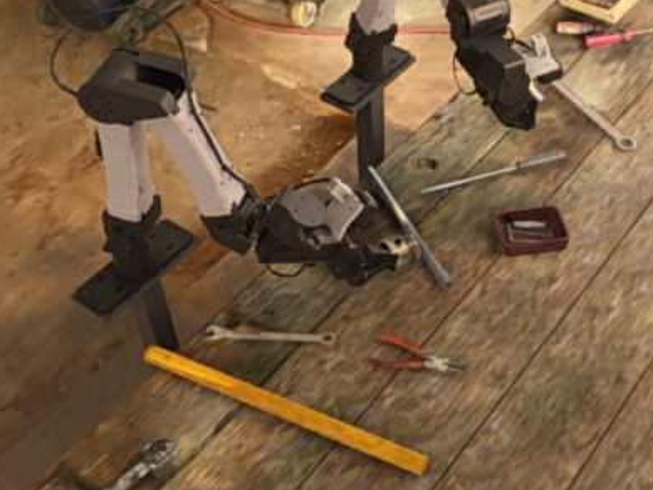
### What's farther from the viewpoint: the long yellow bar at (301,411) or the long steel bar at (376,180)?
long steel bar

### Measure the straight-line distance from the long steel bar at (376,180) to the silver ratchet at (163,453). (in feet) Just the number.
2.0

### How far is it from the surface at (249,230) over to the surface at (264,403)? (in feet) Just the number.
0.8

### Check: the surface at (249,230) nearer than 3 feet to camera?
No

